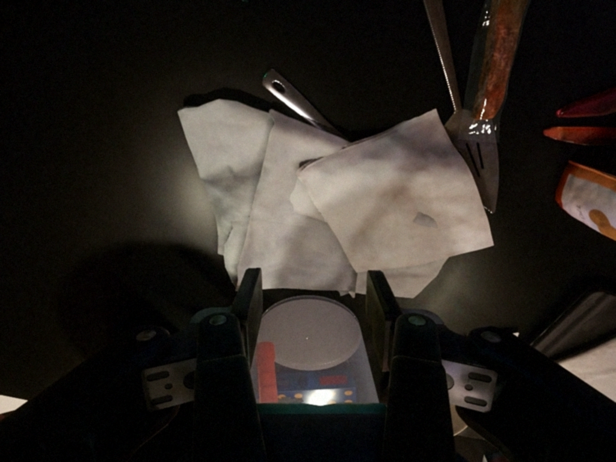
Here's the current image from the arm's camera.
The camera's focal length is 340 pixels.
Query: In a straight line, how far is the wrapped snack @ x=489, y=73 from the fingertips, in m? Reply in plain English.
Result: Straight-line range from the fingertips to the wrapped snack @ x=489, y=73: 0.302 metres.
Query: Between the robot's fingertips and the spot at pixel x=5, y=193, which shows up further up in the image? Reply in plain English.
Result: In the image, the spot at pixel x=5, y=193 appears further up.
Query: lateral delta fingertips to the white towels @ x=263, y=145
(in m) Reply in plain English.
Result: The lateral offset of the white towels @ x=263, y=145 from the gripper fingertips is 0.049 metres to the left.
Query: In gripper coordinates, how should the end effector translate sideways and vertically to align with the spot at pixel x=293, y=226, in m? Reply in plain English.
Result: The alignment correction needed for the spot at pixel x=293, y=226 in the gripper's frame is 0.021 metres to the left and 0.054 metres down.
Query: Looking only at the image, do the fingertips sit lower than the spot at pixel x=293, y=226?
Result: Yes.
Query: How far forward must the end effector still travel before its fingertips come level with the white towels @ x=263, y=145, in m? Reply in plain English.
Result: To be level with the white towels @ x=263, y=145, the gripper must still advance 0.239 metres.
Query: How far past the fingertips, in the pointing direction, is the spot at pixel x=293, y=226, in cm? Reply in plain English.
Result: The remaining forward travel before the fingers are even with the spot at pixel x=293, y=226 is 27.1 centimetres.
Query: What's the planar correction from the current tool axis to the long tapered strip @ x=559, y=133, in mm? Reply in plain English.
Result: To line the gripper up with the long tapered strip @ x=559, y=133 in its own frame, it should move 274 millimetres to the right and 56 millimetres up.
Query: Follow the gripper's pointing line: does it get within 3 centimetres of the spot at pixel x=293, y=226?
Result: no
